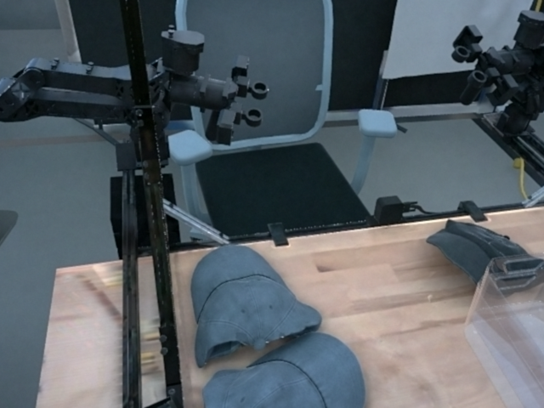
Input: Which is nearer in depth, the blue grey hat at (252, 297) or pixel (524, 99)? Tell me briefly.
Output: The nearer one is the blue grey hat at (252, 297).
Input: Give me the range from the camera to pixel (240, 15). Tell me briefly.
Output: 1.42 m, roughly.
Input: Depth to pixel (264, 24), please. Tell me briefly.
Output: Its depth is about 1.45 m.
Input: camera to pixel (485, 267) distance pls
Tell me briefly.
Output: Approximately 0.76 m.
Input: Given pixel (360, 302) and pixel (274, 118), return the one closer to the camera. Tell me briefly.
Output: Pixel (360, 302).
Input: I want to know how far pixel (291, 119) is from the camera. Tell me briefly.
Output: Close to 1.64 m.
